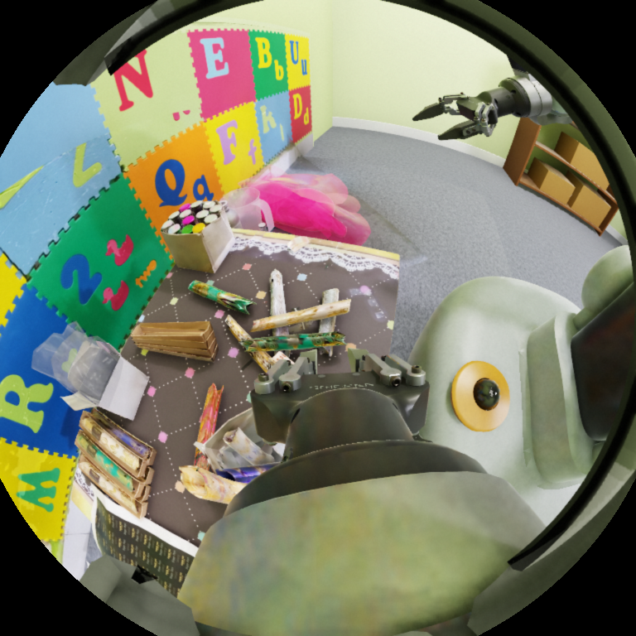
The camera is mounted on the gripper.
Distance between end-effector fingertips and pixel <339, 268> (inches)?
7.3 in
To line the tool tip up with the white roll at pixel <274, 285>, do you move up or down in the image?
Up
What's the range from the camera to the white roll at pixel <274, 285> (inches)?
13.6 in
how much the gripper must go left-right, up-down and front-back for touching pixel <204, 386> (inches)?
Left: 6.3 in, down: 2.4 in and forward: 1.6 in
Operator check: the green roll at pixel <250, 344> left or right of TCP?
Left
